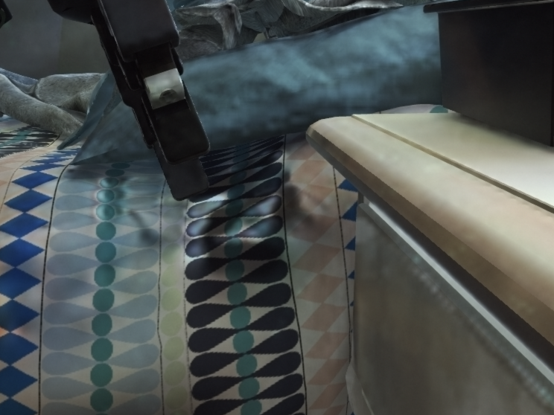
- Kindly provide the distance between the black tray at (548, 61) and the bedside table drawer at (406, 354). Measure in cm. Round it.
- About 16 cm, straight-line.
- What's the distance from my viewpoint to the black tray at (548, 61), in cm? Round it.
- I'd estimate 26 cm.
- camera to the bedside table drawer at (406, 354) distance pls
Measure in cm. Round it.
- About 32 cm.
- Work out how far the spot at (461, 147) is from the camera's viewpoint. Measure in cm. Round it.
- Maybe 27 cm.
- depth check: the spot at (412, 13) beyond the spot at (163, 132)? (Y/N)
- Y
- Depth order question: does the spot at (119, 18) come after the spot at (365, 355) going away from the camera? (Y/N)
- N
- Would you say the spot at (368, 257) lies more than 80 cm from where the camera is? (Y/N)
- N
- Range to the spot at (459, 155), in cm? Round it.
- Maybe 25 cm.
